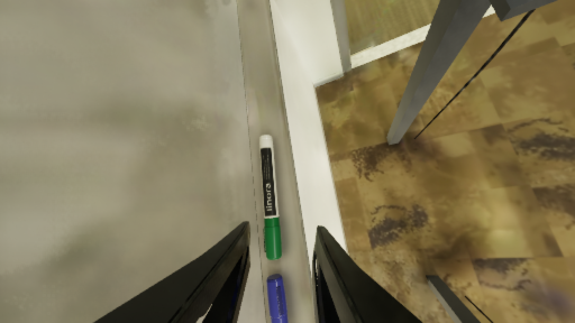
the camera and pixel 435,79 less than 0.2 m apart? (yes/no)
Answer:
No
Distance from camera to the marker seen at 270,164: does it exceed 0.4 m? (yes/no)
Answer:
No
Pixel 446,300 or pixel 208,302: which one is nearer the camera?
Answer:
That's pixel 208,302.
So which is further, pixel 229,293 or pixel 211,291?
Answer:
The farther one is pixel 229,293.
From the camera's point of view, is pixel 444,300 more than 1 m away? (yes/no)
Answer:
No
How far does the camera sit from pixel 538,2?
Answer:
Approximately 0.143 m.
